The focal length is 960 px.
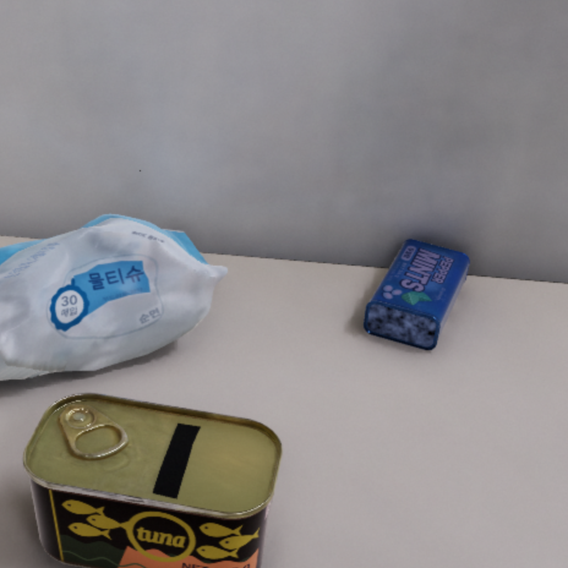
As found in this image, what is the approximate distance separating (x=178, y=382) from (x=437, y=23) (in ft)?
0.773

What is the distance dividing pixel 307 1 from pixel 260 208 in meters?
0.126

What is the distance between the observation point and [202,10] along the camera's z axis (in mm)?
522

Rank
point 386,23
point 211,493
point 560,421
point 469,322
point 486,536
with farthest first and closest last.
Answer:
point 469,322 > point 386,23 > point 560,421 > point 486,536 > point 211,493

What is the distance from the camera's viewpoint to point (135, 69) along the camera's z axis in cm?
54.0

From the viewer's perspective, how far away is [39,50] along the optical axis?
0.535 meters

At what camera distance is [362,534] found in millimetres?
416

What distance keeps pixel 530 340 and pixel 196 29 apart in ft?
0.836

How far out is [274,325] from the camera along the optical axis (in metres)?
0.542

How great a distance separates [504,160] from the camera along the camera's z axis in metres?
0.566

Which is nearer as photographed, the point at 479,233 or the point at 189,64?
the point at 189,64

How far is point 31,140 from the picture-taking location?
0.564m

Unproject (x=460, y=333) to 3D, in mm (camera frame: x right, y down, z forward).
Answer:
(101, 29, 551)

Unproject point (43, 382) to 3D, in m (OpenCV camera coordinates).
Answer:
(-0.123, 0.050, 0.482)

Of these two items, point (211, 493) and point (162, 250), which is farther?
point (162, 250)

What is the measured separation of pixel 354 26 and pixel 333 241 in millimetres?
133

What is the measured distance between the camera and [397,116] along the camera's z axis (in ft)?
1.812

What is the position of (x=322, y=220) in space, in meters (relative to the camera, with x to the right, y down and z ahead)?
(0.023, -0.038, 0.589)

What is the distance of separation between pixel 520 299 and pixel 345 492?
20.9 centimetres

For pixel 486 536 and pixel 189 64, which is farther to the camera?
pixel 189 64

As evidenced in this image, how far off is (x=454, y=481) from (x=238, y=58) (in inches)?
10.10

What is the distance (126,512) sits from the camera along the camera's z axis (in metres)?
0.360

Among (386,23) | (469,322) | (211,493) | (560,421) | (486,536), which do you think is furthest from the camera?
(469,322)
